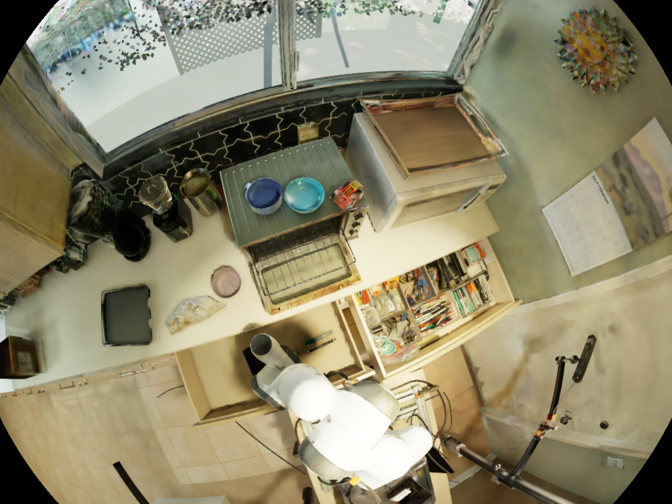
required jaw opening for the light blue bowl at (310, 195) ... 112 millimetres
viewer distance to the pink bowl at (228, 281) ... 919 millimetres
the coffee maker at (90, 210) to the wooden tray at (426, 139) dist ... 1179 millimetres
real distance the black tray at (117, 323) to the white microwave at (390, 211) ... 1213 millimetres
